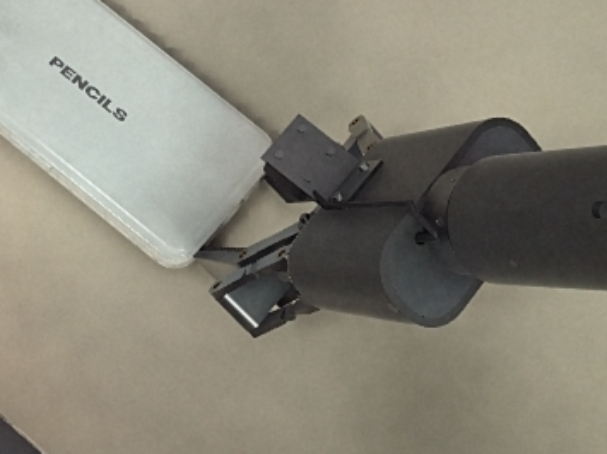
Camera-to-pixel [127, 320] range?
Somewhere near 629 mm.
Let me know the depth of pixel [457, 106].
695 mm.
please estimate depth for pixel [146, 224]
About 617 mm from the camera.
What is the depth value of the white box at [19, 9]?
Estimated at 635 mm.
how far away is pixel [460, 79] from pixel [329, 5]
87 mm or so.
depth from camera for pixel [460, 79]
Close to 700 mm.
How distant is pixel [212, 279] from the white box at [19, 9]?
Roughly 177 mm.
